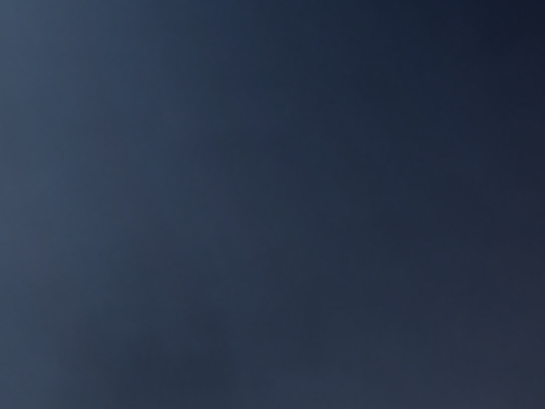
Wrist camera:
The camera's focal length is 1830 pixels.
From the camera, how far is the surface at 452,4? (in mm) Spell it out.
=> Eighty-nine millimetres.
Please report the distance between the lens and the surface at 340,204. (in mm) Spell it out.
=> Eighty-eight millimetres.
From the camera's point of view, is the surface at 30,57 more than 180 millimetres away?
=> No.
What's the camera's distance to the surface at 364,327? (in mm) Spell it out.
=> Eighty-seven millimetres.
